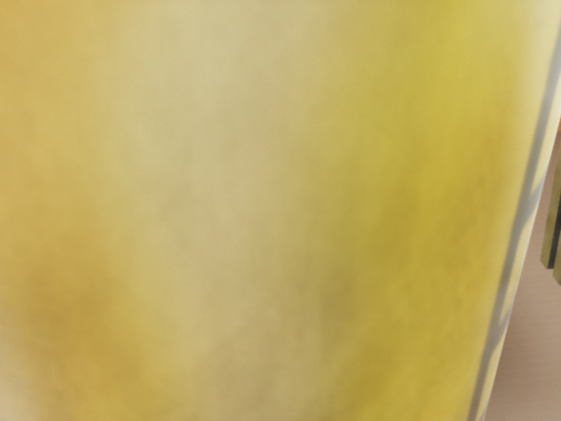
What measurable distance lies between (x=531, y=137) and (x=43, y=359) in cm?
4.7

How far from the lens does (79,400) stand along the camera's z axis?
0.067 meters

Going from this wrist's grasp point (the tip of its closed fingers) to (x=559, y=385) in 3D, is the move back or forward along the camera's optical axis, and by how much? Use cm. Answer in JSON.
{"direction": "forward", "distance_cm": 163.4}

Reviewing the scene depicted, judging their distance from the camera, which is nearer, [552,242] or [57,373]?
[57,373]

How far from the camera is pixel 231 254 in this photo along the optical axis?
57mm

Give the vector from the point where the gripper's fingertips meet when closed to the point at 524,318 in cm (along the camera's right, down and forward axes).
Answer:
(62.2, 27.9, 182.3)

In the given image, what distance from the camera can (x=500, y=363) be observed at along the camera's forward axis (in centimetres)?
179.0

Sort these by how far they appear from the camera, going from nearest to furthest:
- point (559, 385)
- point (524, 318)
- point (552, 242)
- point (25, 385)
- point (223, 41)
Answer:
point (223, 41), point (25, 385), point (552, 242), point (559, 385), point (524, 318)

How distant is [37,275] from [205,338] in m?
0.014

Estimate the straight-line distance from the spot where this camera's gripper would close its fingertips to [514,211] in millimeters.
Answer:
43

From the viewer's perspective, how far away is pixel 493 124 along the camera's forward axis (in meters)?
0.060

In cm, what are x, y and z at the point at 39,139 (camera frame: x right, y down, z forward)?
(-1.7, -0.5, 5.2)

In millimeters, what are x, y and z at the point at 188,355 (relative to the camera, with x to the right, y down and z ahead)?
(-8, 12, 63)

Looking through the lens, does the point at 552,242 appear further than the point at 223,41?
Yes

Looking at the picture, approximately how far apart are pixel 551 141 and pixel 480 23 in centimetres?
2.5

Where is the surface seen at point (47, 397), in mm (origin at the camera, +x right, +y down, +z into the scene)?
(-21, 17, 68)

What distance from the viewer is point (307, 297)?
0.061 metres

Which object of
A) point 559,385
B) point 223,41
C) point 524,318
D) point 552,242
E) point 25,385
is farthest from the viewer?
point 524,318

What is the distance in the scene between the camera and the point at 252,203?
55 mm

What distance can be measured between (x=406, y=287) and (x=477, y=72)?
0.063 ft

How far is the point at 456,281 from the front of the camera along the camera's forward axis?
0.225 ft

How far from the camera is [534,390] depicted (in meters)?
1.721

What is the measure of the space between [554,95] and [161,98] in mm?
37

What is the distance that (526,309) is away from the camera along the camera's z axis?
6.411 feet

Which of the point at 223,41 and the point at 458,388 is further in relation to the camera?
the point at 458,388

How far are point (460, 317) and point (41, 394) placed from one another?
0.040 metres
